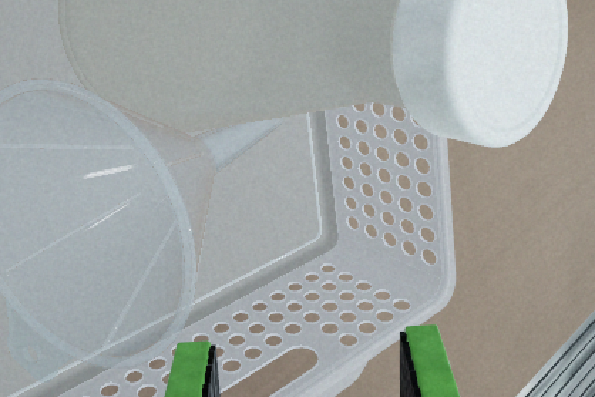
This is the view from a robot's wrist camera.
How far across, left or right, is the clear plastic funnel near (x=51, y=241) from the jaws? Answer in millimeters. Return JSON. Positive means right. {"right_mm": -93}
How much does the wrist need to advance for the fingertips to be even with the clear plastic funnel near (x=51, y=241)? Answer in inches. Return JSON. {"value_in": 5.2}
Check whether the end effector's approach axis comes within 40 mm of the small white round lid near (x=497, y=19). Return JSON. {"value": false}
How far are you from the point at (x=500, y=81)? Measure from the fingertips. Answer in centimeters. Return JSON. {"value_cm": 8.7}
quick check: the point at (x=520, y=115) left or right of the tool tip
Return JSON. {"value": "right"}
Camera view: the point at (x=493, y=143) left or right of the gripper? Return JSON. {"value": "right"}
